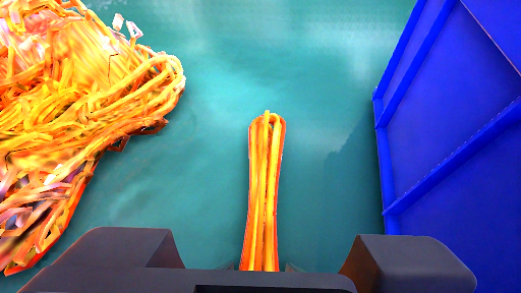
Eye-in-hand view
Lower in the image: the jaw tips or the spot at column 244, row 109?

the jaw tips

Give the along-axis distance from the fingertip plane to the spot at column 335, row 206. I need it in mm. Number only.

42

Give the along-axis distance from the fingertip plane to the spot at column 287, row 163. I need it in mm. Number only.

76

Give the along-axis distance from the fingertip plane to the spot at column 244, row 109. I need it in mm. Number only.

136

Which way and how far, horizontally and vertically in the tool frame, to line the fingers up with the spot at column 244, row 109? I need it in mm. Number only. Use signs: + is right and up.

-19, 82

